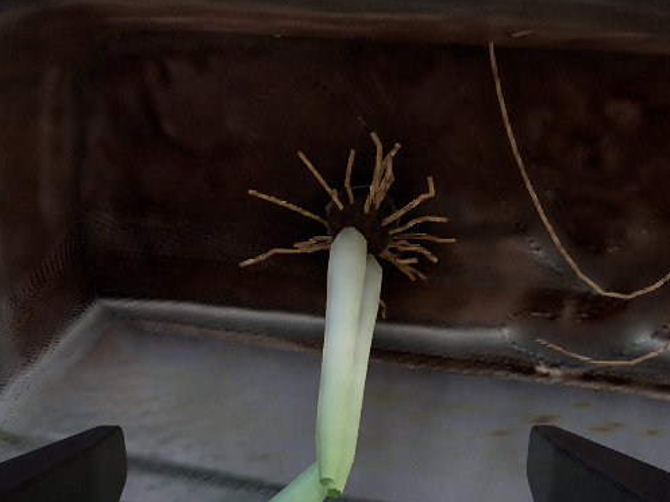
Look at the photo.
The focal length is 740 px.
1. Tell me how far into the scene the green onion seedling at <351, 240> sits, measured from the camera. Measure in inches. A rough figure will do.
The depth is 7 inches.
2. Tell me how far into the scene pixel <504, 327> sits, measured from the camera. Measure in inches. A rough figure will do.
The depth is 8 inches.
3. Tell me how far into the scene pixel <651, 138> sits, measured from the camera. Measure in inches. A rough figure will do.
The depth is 7 inches.
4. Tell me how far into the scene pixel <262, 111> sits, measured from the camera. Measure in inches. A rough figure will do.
The depth is 8 inches.
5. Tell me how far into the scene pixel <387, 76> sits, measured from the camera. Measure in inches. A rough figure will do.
The depth is 8 inches.
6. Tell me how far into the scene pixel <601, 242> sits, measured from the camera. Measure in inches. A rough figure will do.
The depth is 8 inches.
